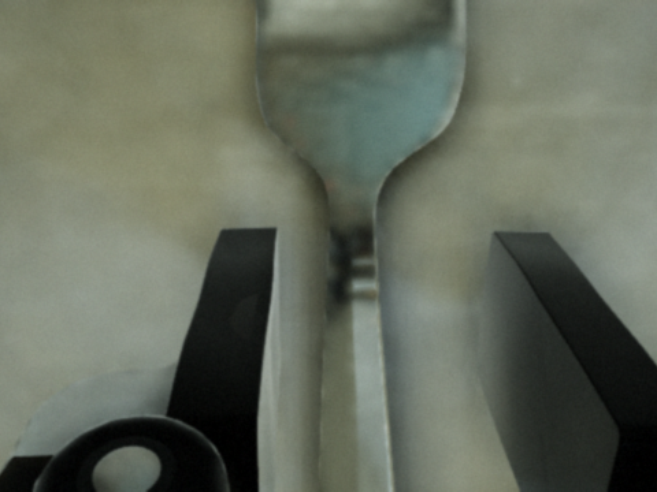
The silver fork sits 2.8 centimeters from the gripper's fingertips.
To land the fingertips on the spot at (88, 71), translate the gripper 4.2 centimeters to the left, 2.3 centimeters up and 2.8 centimeters forward.
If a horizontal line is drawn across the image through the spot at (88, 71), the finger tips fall below it.
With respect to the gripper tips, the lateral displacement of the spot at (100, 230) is 4.2 centimeters to the left.
